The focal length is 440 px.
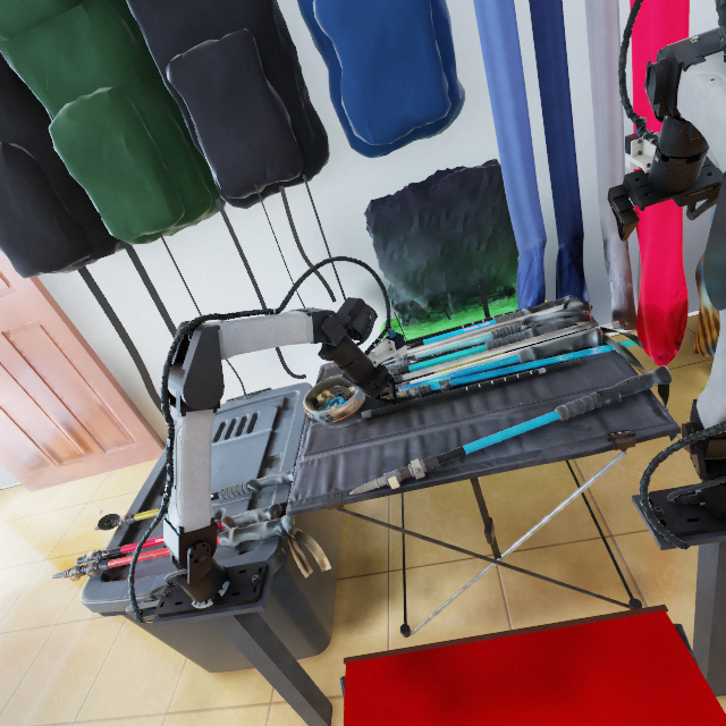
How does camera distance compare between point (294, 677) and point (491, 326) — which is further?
point (491, 326)

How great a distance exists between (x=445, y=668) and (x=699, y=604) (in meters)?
0.444

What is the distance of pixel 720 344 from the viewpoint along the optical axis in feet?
1.548

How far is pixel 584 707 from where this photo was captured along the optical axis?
1.934 feet

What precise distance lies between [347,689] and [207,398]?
1.619ft

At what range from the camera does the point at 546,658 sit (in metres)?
0.636

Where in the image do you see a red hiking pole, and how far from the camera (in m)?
[267, 531], 0.914 m

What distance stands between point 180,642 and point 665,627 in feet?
3.362

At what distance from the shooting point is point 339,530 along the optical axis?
4.695 feet

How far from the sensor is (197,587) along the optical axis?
2.353 ft

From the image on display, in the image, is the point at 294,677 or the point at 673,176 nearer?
the point at 673,176

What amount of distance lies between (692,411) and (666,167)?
0.316m

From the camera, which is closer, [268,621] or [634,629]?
[634,629]

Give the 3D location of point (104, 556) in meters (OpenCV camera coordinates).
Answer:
(-0.601, 0.451, 1.034)

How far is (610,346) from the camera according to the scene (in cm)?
94.1

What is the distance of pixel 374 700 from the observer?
2.169 feet

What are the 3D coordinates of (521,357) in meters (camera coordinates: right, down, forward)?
(0.357, -0.012, 1.001)

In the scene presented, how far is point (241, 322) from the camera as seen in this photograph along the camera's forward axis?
0.705 m
